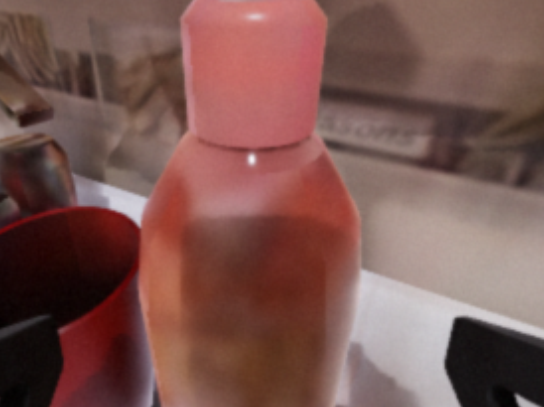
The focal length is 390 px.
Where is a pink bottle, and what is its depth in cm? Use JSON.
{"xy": [274, 245], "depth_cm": 8.6}
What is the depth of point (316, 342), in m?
0.098
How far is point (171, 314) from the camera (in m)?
0.098
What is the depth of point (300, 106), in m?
0.083
